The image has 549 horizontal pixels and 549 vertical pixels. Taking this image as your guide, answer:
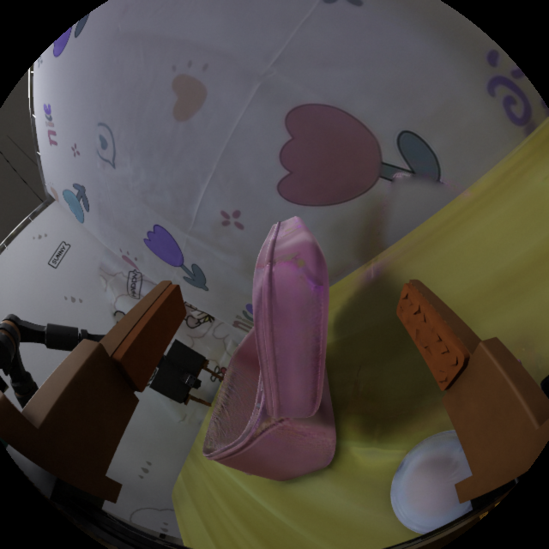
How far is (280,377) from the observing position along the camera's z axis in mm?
101

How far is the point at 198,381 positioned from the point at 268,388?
0.428 m

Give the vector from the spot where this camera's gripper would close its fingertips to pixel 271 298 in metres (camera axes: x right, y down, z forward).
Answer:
(-0.007, 0.001, 0.021)

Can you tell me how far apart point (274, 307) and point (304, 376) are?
41 millimetres

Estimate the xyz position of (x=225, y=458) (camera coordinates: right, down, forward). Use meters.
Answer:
(-0.047, 0.175, 0.155)

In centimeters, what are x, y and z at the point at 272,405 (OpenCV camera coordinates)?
(-0.1, 7.6, 11.3)

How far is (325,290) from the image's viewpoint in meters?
0.088

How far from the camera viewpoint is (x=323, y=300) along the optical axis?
8.7 cm

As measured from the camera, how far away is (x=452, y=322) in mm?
42

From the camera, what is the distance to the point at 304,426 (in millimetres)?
162

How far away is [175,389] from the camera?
0.443 metres

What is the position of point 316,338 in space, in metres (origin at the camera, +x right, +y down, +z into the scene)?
(0.018, 0.028, 0.092)

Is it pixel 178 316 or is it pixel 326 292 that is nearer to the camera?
pixel 178 316

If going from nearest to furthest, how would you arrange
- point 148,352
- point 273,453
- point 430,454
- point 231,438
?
1. point 148,352
2. point 430,454
3. point 273,453
4. point 231,438

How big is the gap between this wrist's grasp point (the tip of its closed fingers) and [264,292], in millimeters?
22

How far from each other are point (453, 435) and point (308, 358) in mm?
113

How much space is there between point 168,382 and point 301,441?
417 millimetres

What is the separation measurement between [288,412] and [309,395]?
0.022m

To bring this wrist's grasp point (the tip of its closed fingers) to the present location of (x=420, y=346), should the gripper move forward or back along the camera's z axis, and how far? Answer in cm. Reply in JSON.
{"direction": "back", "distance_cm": 1.8}

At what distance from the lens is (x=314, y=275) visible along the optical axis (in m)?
0.087

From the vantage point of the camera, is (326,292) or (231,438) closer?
(326,292)

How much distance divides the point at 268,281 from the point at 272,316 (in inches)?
0.57

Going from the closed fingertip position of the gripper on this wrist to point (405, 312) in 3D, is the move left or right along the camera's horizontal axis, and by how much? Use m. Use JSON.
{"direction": "right", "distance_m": 0.037}

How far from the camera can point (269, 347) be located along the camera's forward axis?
9.2 cm

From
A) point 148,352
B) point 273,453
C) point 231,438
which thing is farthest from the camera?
point 231,438

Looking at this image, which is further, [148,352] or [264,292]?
[264,292]

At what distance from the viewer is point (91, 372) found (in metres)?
0.030
